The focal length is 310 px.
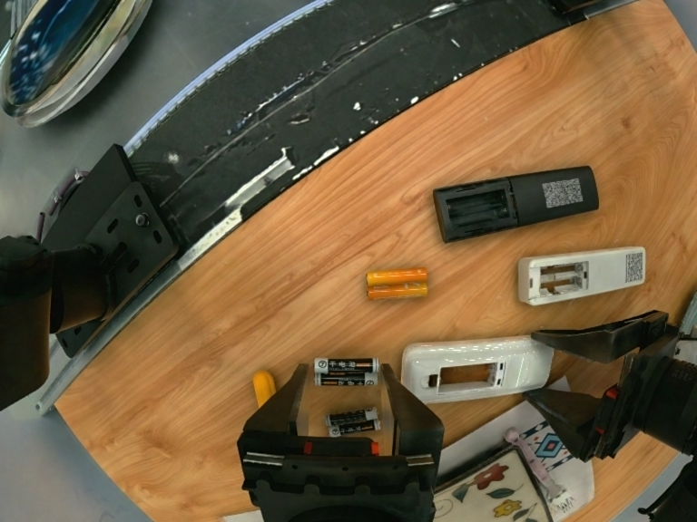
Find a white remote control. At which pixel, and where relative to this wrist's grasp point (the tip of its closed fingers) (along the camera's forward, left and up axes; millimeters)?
(546, 287), offset (13, -160, 61)

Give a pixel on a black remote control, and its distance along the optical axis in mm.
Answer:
[495,200], 216 mm

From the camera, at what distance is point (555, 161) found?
0.214m

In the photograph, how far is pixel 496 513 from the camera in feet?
0.778

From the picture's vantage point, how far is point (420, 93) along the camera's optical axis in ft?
0.686

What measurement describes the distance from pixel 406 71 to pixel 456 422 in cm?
29.7

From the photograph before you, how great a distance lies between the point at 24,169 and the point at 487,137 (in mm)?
505

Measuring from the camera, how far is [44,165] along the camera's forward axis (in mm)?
216

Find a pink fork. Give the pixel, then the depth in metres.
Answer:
[543, 476], 0.232 metres

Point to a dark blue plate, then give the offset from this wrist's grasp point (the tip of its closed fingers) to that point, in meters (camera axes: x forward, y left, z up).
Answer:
(74, 40), offset (-0.046, 0.254, 0.289)

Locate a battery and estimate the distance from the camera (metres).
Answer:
(347, 381), 0.195 metres

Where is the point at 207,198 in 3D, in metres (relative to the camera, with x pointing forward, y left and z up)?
(0.220, 0.109, 0.049)

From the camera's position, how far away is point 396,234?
22.3cm

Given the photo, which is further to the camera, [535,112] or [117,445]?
[117,445]

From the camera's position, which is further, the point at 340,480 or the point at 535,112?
the point at 535,112

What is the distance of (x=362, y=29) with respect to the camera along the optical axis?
0.201 m

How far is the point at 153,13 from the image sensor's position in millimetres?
199

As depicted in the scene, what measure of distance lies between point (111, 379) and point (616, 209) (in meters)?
0.534

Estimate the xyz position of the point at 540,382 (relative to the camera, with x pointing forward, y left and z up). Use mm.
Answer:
(212, -161, -102)

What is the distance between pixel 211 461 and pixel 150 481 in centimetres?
12.3

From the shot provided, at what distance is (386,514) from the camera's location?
0.099 m
